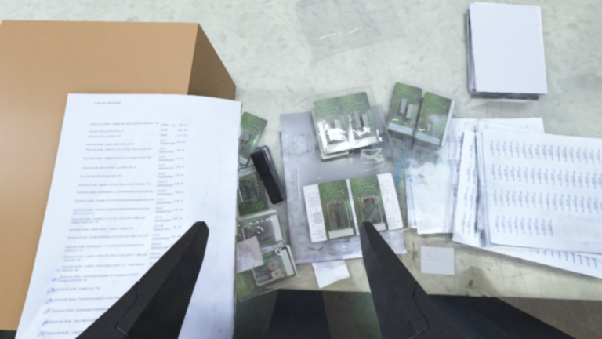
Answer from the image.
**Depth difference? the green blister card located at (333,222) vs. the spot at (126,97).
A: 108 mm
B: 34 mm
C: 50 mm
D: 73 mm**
A

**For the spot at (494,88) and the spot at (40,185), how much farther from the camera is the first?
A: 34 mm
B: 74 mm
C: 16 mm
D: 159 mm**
D

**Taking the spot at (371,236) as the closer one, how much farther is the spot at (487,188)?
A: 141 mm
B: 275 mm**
B

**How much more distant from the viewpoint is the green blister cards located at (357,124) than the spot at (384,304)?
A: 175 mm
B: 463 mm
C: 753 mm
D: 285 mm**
D

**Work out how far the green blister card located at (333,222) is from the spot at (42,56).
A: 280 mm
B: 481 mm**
B

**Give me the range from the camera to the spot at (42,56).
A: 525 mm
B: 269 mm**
B

